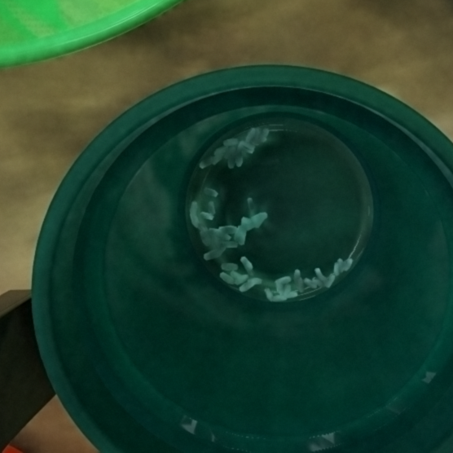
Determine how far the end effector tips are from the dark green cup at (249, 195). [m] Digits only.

0.055

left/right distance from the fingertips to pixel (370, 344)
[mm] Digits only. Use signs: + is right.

21

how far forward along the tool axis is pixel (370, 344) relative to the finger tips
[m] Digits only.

0.012

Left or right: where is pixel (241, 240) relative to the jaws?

left

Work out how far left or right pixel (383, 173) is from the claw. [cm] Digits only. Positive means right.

2.5

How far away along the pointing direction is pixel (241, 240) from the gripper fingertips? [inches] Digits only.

1.9

